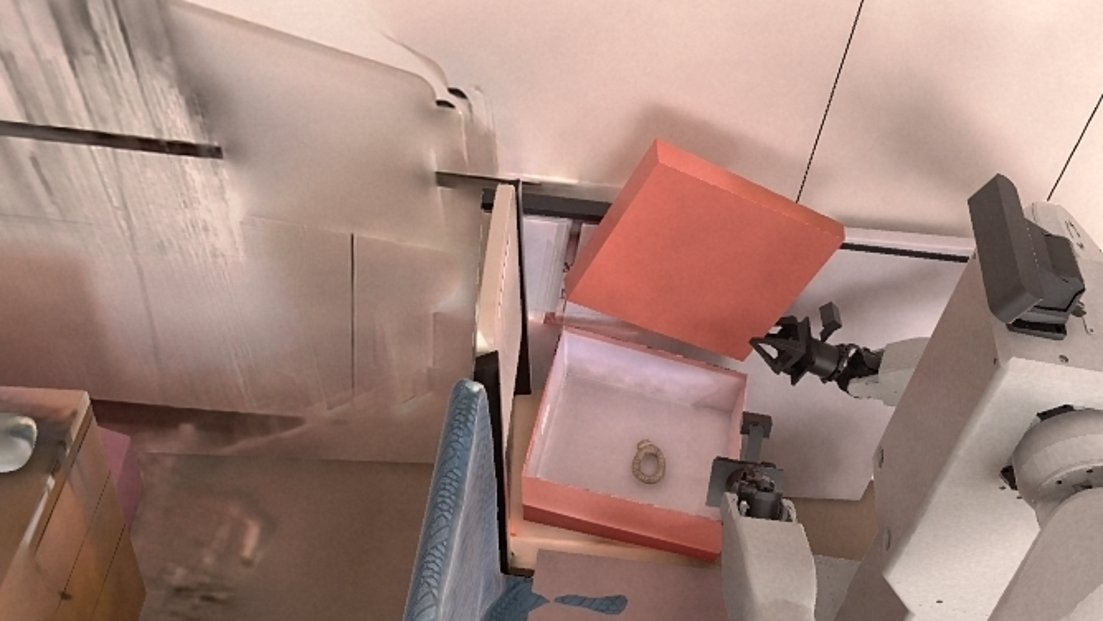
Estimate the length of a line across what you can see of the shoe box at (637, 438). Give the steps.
True size: about 32.4 cm
Edge pixels: (615, 539), (657, 348)
Size in pixels = sqrt((657 - 615)^2 + (539 - 348)^2) = 196 px
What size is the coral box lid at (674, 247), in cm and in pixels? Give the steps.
True size: about 32.9 cm
Edge pixels: (604, 215), (792, 302)
Size in pixels = sqrt((792 - 604)^2 + (302 - 215)^2) = 207 px
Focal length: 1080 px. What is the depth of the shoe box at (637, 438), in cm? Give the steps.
Distance from the camera = focal length * true size / size in pixels = 1080 * 32.4 / 196 = 178.5 cm
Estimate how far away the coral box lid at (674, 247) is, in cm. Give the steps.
Distance from the camera = focal length * true size / size in pixels = 1080 * 32.9 / 207 = 171.7 cm
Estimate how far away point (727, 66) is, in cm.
162.8
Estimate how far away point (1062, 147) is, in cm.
178.4
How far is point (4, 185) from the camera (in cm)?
167.3
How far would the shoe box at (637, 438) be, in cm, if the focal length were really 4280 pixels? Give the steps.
Distance from the camera = focal length * true size / size in pixels = 4280 * 32.4 / 196 = 707.5 cm
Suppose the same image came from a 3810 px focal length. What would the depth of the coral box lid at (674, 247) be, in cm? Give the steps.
Distance from the camera = focal length * true size / size in pixels = 3810 * 32.9 / 207 = 605.6 cm
